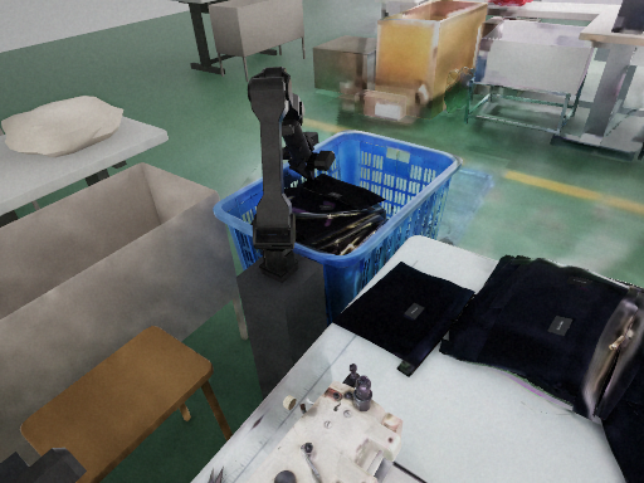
### Quick one: depth of the stool at 81,424 (cm)? Return JSON.
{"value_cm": 99.3}

### Which is farther away in this picture, the black bag at 328,184 or the spot at pixel 326,333? Return JSON.
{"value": "black bag at 328,184"}

### How far away from the viewer does the spot at pixel 533,296 sit (cm)? Return JSON.
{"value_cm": 78.9}

### The spot at pixel 550,403 — depth (cm)? Return JSON.
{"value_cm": 69.3}

### Estimate the camera's range to the spot at pixel 248,371. (Unit: cm) Return JSON.
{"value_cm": 165.6}

### Distance of the stool at 81,424 relative to the black bag at 328,184 (cm)? Return JSON.
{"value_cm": 88.2}

